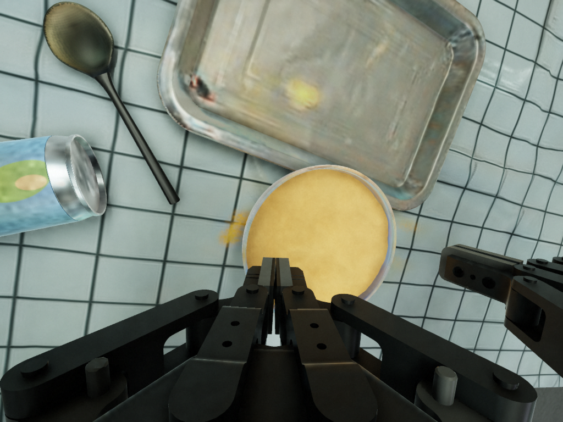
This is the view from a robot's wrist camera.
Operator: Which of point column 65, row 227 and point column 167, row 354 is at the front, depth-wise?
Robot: Pretty sure it's point column 167, row 354.
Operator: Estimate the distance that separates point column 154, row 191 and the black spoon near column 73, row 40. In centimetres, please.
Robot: 10.7 centimeters
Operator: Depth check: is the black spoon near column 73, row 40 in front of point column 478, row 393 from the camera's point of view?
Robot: No.
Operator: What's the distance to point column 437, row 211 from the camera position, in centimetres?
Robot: About 30.6 centimeters.
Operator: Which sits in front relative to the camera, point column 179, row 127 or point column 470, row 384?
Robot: That's point column 470, row 384.
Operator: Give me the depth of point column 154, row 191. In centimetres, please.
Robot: 22.0 centimeters.
